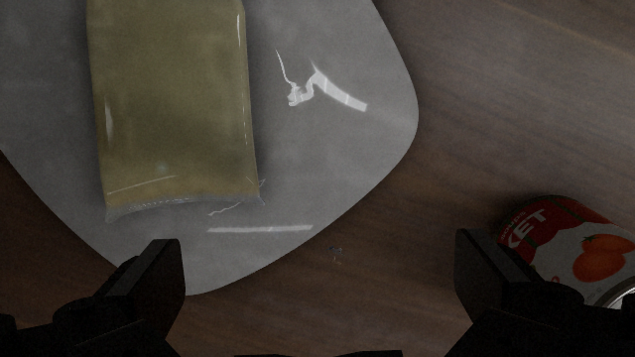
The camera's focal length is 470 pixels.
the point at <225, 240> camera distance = 26.5 cm
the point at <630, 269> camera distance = 19.4 cm
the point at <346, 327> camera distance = 30.4 cm
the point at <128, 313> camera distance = 10.9 cm
